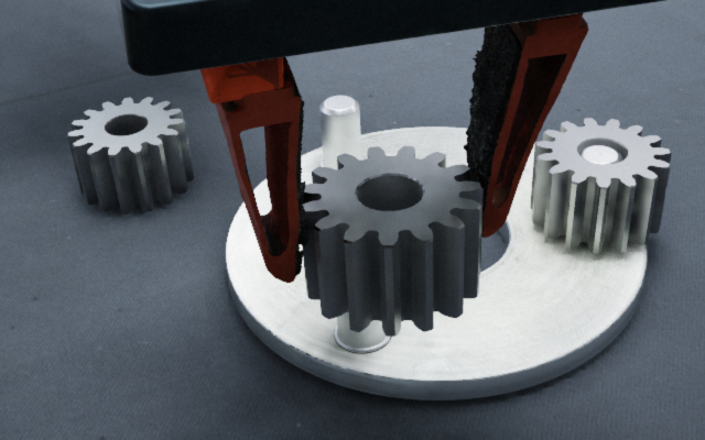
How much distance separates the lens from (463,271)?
0.718 feet

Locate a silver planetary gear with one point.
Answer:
[364, 213]

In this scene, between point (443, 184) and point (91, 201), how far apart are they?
17.9 cm

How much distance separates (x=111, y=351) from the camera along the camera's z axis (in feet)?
0.98

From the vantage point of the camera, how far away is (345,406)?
27.6 cm

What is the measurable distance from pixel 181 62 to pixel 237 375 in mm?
150

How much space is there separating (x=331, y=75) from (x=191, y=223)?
0.390 ft

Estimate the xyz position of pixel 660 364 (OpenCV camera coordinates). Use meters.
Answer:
(0.089, 0.042, 0.283)

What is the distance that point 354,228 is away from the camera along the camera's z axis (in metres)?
0.21

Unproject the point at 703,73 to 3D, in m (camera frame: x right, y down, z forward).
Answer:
(0.151, -0.063, 0.423)

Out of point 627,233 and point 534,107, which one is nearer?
point 534,107

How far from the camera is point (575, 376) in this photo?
0.28 m

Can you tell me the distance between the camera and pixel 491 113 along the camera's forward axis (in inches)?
8.48

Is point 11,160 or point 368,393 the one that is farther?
point 11,160

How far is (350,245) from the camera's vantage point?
0.21 meters

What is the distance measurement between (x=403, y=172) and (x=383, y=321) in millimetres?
36

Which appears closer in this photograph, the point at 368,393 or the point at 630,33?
the point at 368,393

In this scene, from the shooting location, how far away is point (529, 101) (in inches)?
8.61
